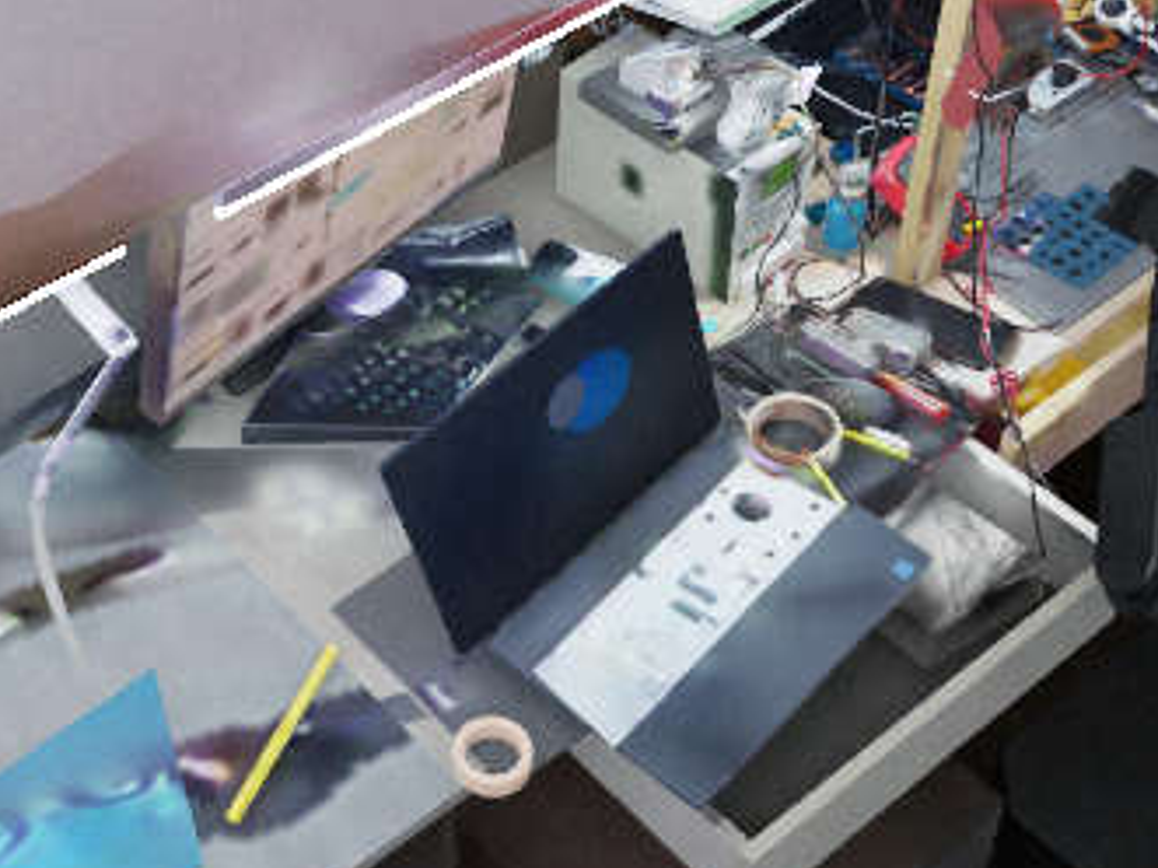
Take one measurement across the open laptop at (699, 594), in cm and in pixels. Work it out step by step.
True size ≈ 25.1 cm
Endpoints: (623, 521), (807, 696)
Size in the image = √((807 - 623)² + (696 - 521)²) = 254 px
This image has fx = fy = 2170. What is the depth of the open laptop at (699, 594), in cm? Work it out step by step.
Distance from the camera = focal length · true size / size in the image = 2170 · 25.1 / 254 = 214.4 cm
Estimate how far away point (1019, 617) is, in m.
2.18
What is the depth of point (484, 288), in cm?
239.0
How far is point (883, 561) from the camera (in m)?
2.08
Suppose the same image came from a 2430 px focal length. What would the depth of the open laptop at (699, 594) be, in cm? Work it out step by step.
Distance from the camera = focal length · true size / size in the image = 2430 · 25.1 / 254 = 240.1 cm
